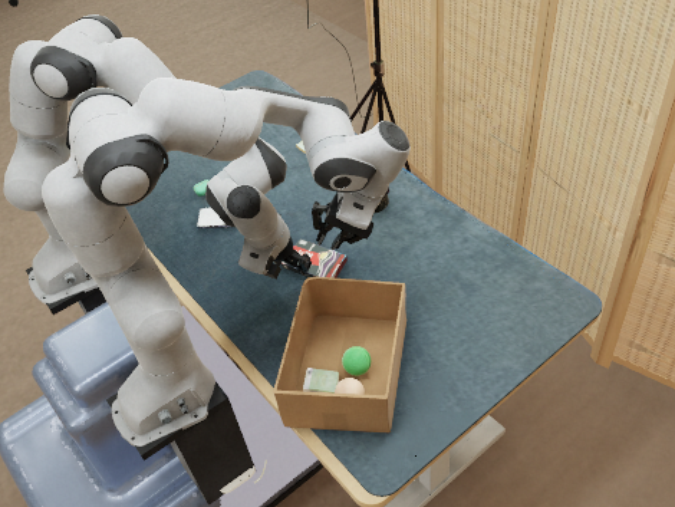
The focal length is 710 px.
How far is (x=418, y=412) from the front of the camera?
1483 mm

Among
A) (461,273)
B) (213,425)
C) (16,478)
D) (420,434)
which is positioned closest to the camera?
(420,434)

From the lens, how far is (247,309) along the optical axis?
5.626 feet

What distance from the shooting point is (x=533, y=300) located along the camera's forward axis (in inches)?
65.11

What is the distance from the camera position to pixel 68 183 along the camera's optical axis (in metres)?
1.076

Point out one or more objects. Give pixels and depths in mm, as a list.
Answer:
- green ball (358, 359): 1512 mm
- brown box (332, 322): 1660 mm

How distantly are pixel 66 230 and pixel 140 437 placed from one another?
1.818 ft

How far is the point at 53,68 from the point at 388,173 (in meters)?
0.631

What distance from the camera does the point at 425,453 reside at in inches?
55.92

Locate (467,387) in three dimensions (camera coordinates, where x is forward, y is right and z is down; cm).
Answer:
(151.4, 27.7, 28.4)

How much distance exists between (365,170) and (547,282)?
657 mm

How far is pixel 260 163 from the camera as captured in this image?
147.4 centimetres

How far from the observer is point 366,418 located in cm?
142.3

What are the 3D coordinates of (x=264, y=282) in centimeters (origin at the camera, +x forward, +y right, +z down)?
(176.9, -17.9, 7.1)

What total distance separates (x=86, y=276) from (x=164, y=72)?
2.109ft

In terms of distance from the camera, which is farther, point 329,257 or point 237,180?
point 329,257

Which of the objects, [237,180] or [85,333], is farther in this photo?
[85,333]

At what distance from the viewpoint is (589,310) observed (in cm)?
162.0
